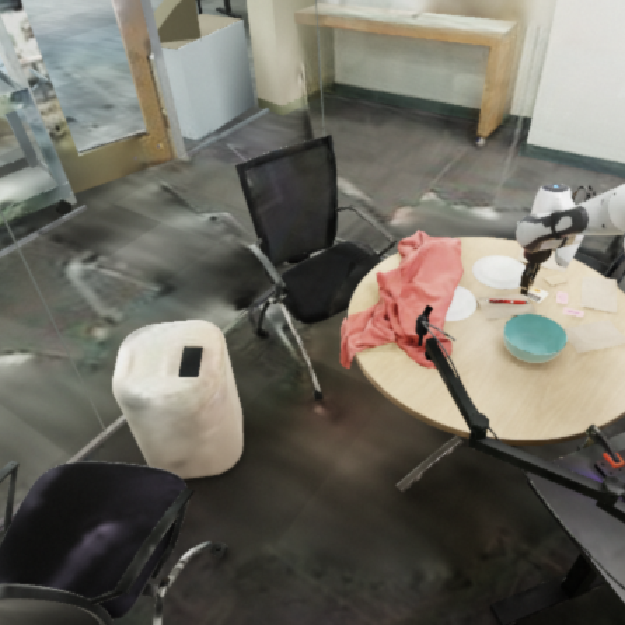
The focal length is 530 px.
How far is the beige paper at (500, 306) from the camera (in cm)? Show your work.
True size ~ 16.5 cm
Opposite edges: (480, 308), (531, 304)
Size in pixels = sqrt((531 - 480)**2 + (308 - 304)**2) = 51 px
Distance = focal length * true size / size in pixels = 530 * 16.5 / 51 = 171.5 cm
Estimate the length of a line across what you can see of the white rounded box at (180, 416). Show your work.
True size ~ 62.0 cm
Opposite edges: (159, 323), (195, 477)
Size in pixels = sqrt((195 - 159)**2 + (477 - 323)**2) = 158 px
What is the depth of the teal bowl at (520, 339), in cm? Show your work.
True size ~ 18.6 cm
Opposite edges: (503, 338), (567, 338)
Size in pixels = 567 - 503 = 64 px
Distance = focal length * true size / size in pixels = 530 * 18.6 / 64 = 154.0 cm
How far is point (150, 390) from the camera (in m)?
1.818
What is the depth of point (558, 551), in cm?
186.7
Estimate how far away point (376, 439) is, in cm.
224.0
